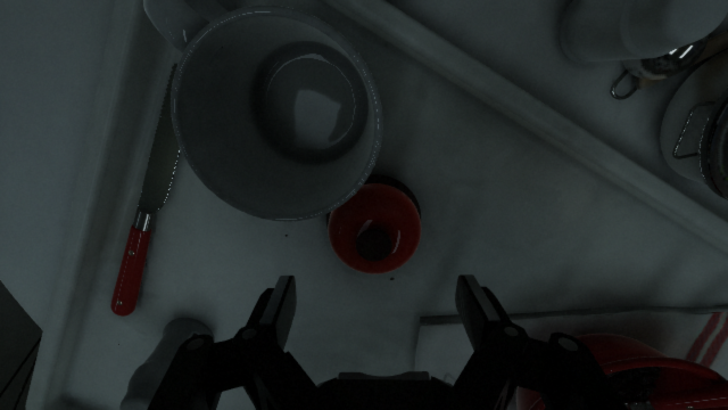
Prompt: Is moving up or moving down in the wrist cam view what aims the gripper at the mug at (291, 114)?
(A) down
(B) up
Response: B

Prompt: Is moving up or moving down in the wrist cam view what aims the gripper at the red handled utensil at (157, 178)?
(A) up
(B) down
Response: A

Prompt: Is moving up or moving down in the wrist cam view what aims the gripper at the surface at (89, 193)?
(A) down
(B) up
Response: B

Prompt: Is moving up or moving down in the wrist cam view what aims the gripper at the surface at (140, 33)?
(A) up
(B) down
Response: A

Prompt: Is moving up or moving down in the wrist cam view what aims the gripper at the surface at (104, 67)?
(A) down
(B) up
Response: B

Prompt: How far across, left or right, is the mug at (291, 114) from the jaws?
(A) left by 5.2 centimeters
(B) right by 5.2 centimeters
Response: A

